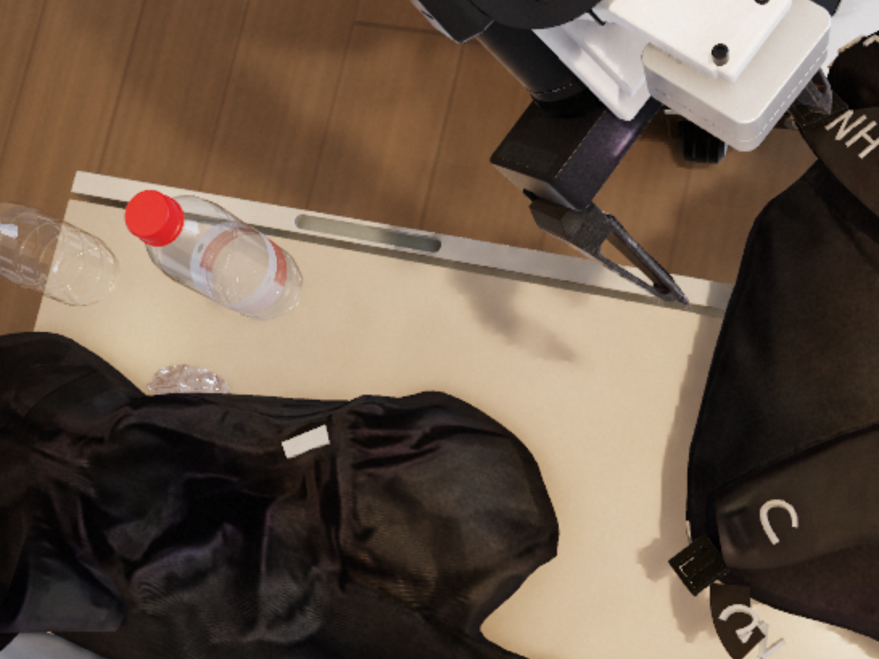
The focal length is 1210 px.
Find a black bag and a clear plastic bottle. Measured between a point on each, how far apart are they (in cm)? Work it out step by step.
Black bag: pixel (208, 577), depth ≈ 80.3 cm
Clear plastic bottle: pixel (53, 269), depth ≈ 88.6 cm
Gap in the image plane ≈ 24.4 cm
Depth gap = 88.6 - 80.3 = 8.3 cm
Straight-line distance = sqrt(gap in the image plane^2 + depth gap^2) = sqrt(24.4^2 + 8.3^2) = 25.8 cm
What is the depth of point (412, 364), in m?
0.905
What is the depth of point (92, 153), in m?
1.754
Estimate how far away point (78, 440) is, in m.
0.812
